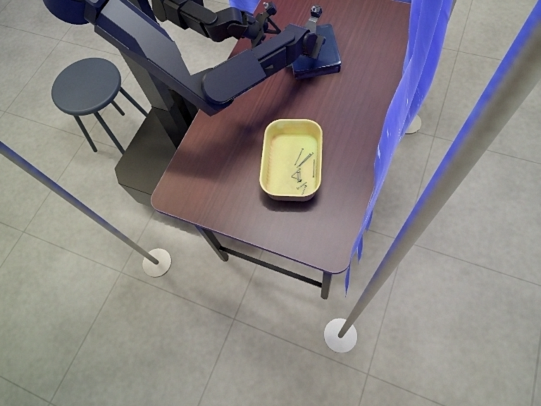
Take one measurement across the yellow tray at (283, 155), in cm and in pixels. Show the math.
Physical size ≈ 16.9 cm
Edge pixels: (262, 158), (321, 160)
Size in the image = √((321 - 262)² + (160 - 158)²) = 59 px
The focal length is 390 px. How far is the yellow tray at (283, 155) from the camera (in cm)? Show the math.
Distance = focal length × physical size / size in the image = 390 × 16.9 / 59 = 111.7 cm
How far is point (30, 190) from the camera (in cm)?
210.0
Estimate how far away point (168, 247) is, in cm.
188.8
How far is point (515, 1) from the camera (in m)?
2.312
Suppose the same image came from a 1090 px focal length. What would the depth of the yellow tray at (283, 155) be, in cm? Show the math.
Distance = focal length × physical size / size in the image = 1090 × 16.9 / 59 = 312.2 cm
